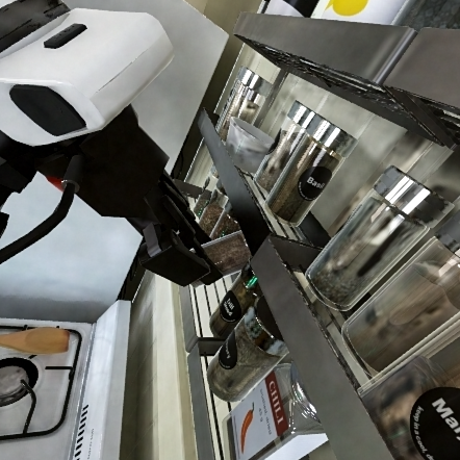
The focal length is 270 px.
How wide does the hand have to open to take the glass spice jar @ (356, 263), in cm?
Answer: I'd estimate 3.9 centimetres.
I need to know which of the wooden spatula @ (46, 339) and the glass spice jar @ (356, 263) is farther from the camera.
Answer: That's the wooden spatula.
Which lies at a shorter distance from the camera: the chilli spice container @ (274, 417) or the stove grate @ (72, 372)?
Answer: The chilli spice container is nearer.
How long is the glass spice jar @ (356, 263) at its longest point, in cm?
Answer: It comes to about 7.3 centimetres.
